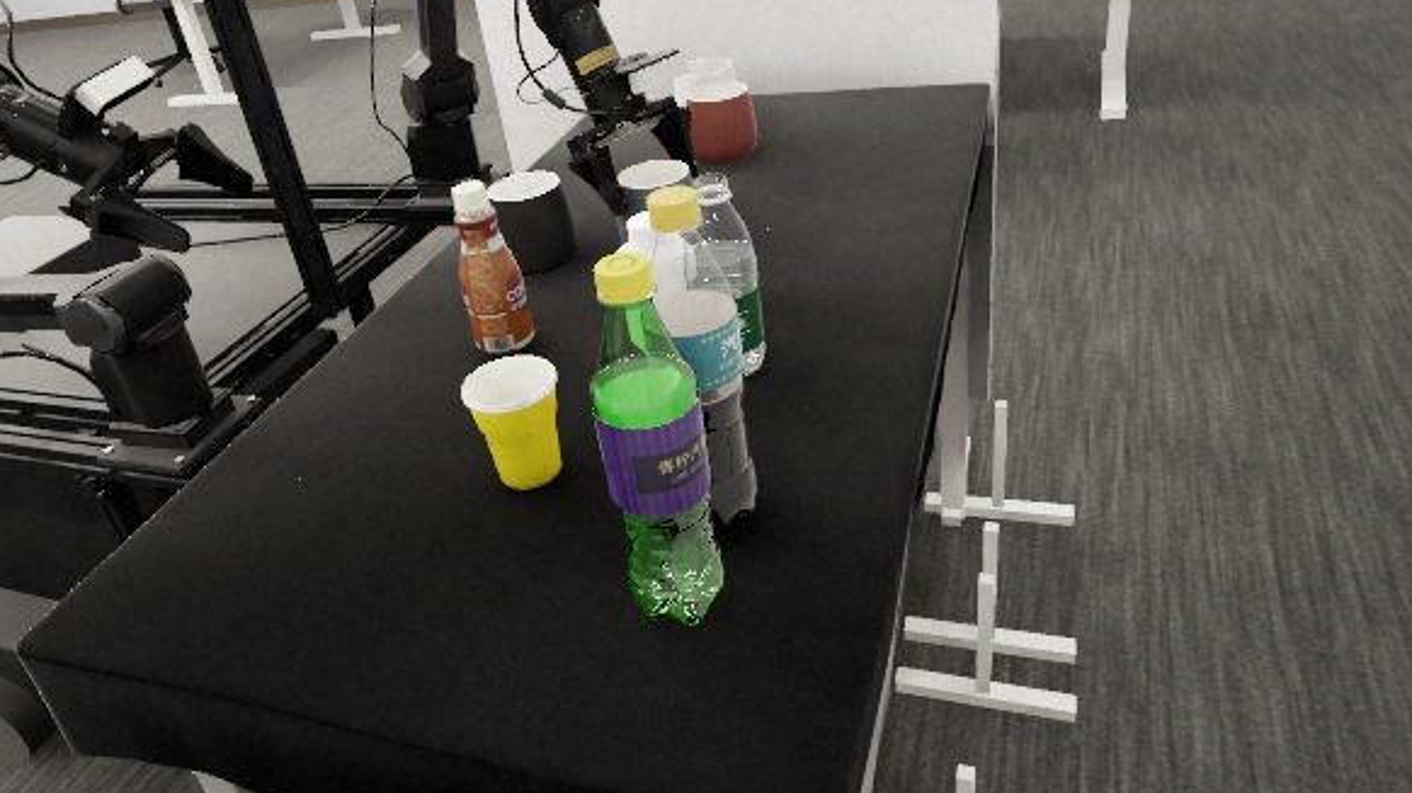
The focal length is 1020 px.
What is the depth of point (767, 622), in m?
0.633
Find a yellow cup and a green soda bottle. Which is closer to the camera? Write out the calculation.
Yellow cup: at (508, 377), depth ≈ 80.2 cm
Green soda bottle: at (648, 469), depth ≈ 56.7 cm
Compare the depths: 56.7 < 80.2
Answer: green soda bottle
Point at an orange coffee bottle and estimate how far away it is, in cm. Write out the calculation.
Pixel: (493, 333)
Endpoints: (463, 182), (511, 353)
Apparent span = √((511 - 463)² + (353 - 182)²) = 178 px
Physical span ≈ 16.8 cm
Distance = focal length · physical span / apparent span = 1020 · 16.8 / 178 = 96.3 cm
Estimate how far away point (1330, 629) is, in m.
1.456
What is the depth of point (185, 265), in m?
1.504
